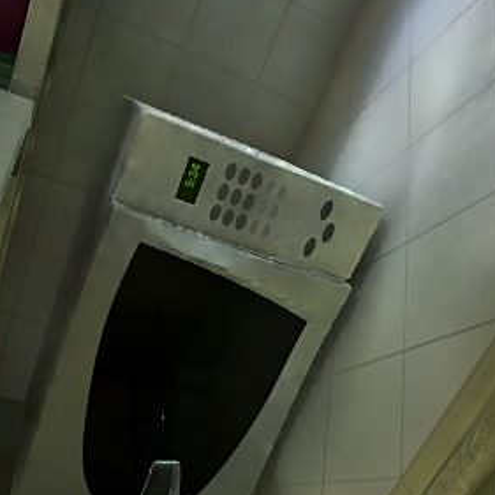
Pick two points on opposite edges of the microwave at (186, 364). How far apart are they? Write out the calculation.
Actual size ≈ 29.5 cm
Endpoints: (52, 310), (290, 407)
Size in the image = √((290 − 52)² + (407 − 310)²) = 257 px
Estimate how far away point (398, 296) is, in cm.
51.6
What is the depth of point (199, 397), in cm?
56.6
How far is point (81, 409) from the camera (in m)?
0.543
